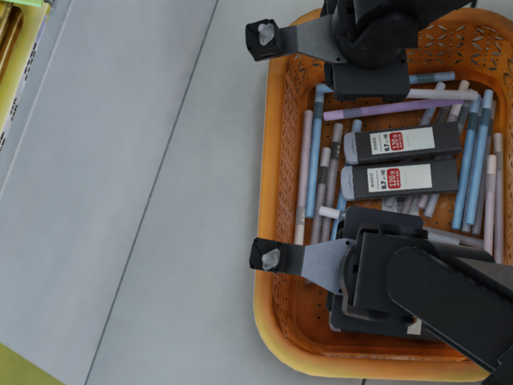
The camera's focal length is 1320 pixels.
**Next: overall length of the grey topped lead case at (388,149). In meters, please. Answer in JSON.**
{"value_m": 0.11}

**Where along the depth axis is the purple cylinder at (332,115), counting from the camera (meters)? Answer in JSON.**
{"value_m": 1.28}

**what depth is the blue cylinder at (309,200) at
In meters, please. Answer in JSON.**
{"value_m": 1.26}

